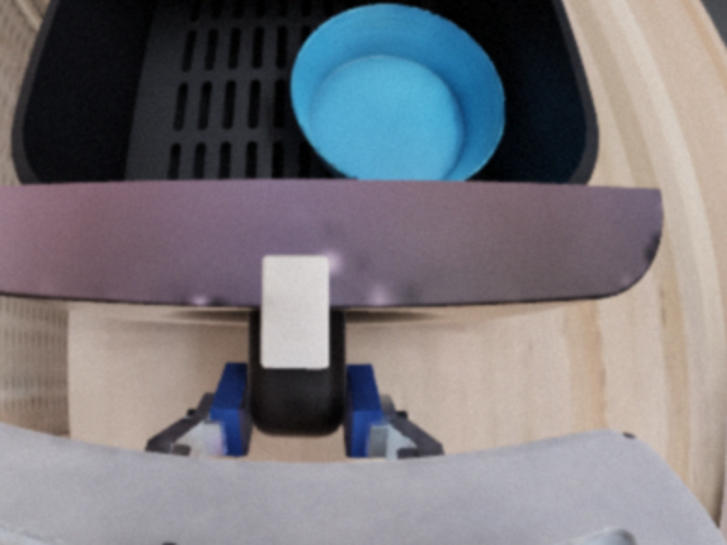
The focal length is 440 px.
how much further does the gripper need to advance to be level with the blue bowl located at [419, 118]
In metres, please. 0.116m
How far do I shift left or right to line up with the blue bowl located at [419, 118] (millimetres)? 71mm to the right
